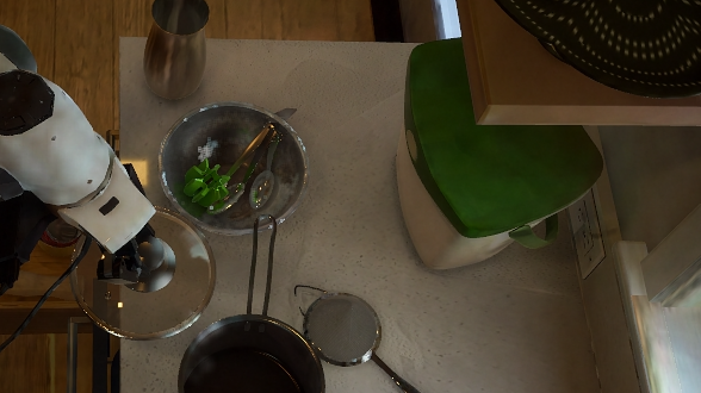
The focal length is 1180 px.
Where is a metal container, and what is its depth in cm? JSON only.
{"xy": [172, 55], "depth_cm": 156.4}
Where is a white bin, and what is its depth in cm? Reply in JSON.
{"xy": [531, 180], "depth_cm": 140.1}
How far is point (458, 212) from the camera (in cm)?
138.1
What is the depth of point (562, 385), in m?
1.529
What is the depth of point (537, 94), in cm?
109.0
